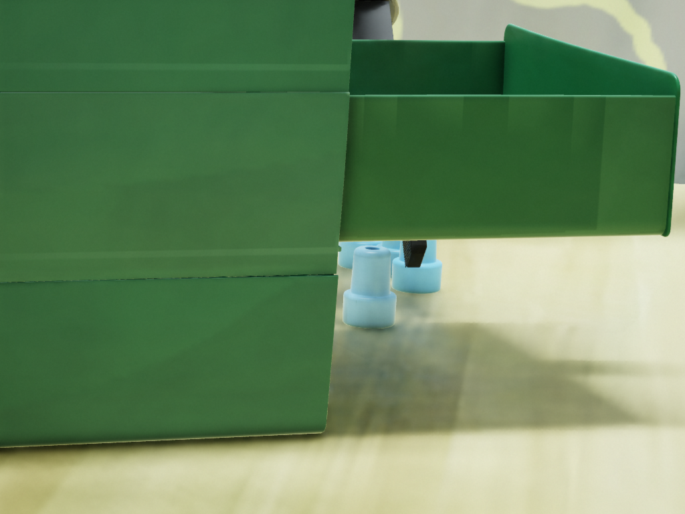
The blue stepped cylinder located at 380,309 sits 129.9 cm from the camera.
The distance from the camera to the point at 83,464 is 104.0 cm.
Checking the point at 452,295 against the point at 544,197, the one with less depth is the point at 544,197.
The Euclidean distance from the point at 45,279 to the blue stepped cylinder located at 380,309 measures 29.0 cm.
